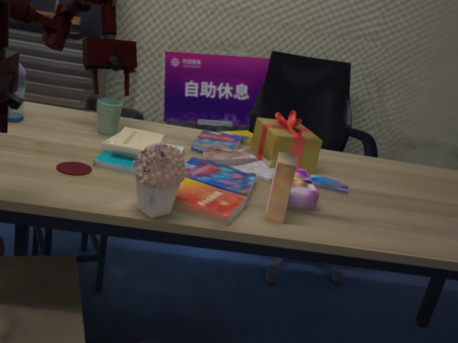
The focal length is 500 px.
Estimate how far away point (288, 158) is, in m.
1.236
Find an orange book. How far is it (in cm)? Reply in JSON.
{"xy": [218, 201], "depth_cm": 123.3}
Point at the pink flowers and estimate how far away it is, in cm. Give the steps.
Pixel: (160, 196)
Opposite edges: (157, 142), (165, 214)
Size in pixels = sqrt((165 - 157)**2 + (214 - 142)**2) = 72 px
Real size ~ 17.0 cm
Depth = focal length * real size / size in pixels = 500 * 17.0 / 72 = 118.1 cm
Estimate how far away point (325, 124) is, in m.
2.598
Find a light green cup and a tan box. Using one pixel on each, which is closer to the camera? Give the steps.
Light green cup: pixel (105, 107), depth ~ 157.6 cm
Tan box: pixel (288, 165), depth ~ 118.6 cm
Compare the depths: 118.6 < 157.6
Closer to the camera: tan box
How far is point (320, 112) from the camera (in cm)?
260.4
